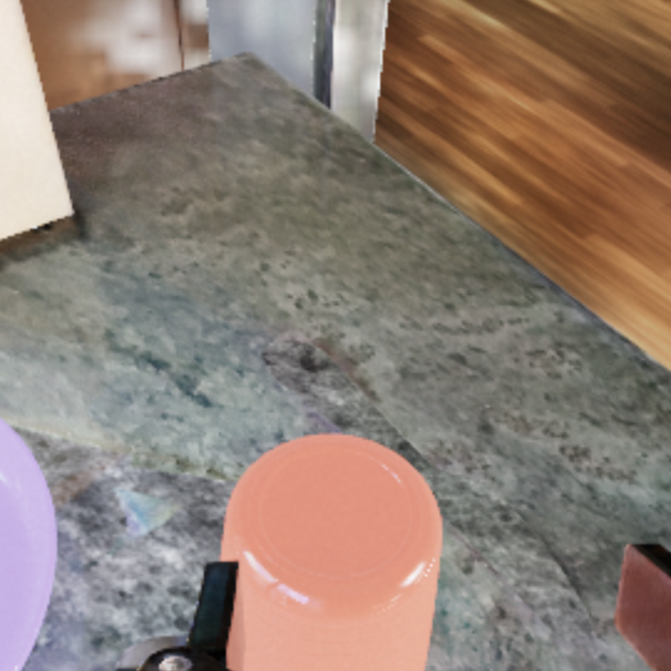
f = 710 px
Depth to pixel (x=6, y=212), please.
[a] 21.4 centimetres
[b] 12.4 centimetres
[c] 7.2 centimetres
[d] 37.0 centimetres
[d] 37.0 centimetres
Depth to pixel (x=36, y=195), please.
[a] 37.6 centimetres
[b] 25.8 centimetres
[a] 37.6 centimetres
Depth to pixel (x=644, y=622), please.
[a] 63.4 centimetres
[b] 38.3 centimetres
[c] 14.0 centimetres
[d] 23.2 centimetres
[c] 14.0 centimetres
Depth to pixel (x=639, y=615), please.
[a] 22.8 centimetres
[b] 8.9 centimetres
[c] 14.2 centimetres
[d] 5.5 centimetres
[c] 14.2 centimetres
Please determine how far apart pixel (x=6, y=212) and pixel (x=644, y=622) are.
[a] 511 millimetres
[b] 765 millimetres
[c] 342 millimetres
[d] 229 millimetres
[c] 342 millimetres
